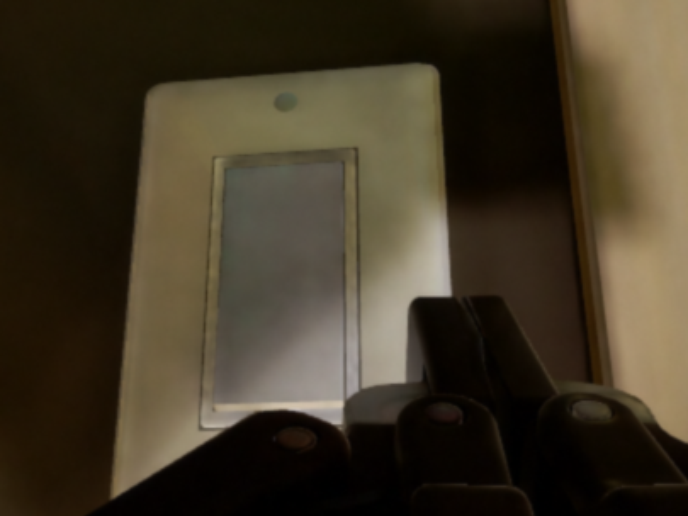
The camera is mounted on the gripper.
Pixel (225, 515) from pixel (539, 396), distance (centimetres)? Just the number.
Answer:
4.9
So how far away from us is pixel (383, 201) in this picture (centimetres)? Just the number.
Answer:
24.2
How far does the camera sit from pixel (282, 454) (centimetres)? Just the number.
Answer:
11.5
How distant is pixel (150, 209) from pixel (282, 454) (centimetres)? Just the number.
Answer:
14.2
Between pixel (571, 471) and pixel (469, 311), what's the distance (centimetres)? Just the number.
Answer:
4.9
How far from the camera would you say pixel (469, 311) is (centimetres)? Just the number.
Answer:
16.3
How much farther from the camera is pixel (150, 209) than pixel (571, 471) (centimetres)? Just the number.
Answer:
13.1
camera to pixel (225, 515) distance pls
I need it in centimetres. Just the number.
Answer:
10.5
